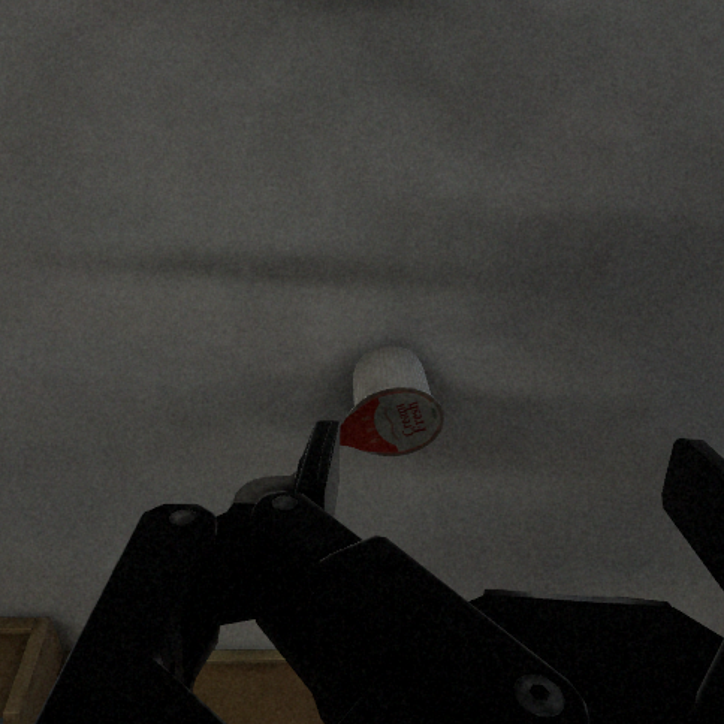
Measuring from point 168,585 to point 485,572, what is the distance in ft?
0.919

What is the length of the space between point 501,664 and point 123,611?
0.053m

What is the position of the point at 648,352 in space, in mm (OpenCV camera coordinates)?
(116, -4, 241)

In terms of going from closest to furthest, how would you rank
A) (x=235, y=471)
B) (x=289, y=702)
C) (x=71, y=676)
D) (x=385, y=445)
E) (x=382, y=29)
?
(x=71, y=676)
(x=382, y=29)
(x=385, y=445)
(x=235, y=471)
(x=289, y=702)

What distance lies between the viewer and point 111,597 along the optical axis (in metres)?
0.088

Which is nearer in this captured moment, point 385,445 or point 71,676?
point 71,676

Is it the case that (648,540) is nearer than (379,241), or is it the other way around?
(379,241)

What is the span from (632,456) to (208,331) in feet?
0.665

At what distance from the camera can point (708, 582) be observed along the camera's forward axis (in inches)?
14.35

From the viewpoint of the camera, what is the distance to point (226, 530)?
0.368ft

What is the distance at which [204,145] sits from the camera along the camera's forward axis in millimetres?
177

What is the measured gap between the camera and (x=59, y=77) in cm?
16.2

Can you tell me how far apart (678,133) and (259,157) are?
12.9 cm

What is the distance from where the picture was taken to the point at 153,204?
0.187 meters

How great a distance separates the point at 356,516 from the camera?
0.973 feet

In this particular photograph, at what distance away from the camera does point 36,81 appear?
0.534 feet

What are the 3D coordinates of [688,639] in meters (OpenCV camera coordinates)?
(0.048, 0.041, 0.088)

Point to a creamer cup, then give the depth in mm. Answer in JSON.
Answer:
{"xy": [409, 415], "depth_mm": 213}
